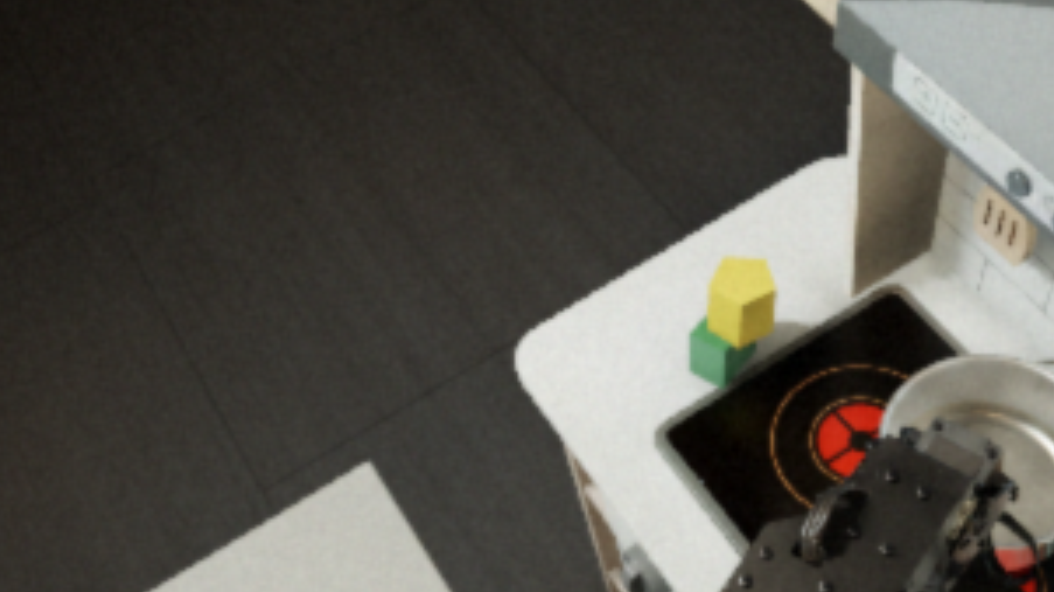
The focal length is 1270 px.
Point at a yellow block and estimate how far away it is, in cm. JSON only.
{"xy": [737, 317], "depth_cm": 74.4}
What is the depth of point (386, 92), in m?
1.769
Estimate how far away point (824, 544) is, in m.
0.422
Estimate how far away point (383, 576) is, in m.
0.903
